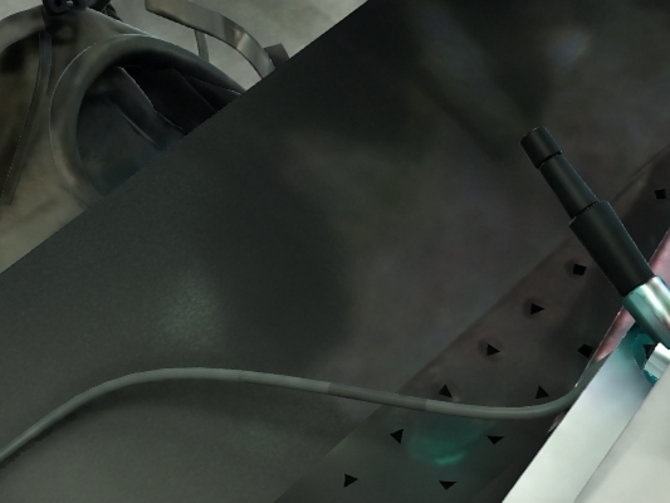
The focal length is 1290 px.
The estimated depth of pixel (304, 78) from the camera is 0.581 metres.
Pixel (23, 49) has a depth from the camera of 0.926 metres.
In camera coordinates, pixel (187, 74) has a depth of 0.981 metres.
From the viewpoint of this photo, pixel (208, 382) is 0.506 metres away.
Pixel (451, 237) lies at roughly 0.537 metres from the camera.
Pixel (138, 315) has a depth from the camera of 0.522 metres.
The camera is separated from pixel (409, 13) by 0.599 metres.
